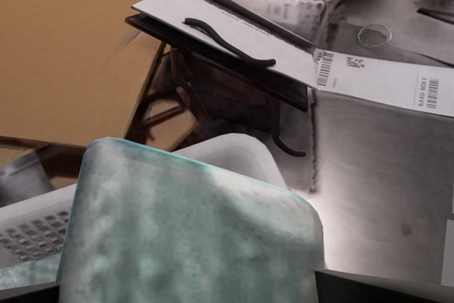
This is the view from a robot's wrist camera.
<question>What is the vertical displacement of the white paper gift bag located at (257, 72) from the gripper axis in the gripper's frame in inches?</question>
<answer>4.1 in up</answer>
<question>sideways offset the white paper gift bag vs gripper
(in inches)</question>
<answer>1.7 in right</answer>
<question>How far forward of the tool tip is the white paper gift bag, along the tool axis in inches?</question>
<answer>7.1 in</answer>
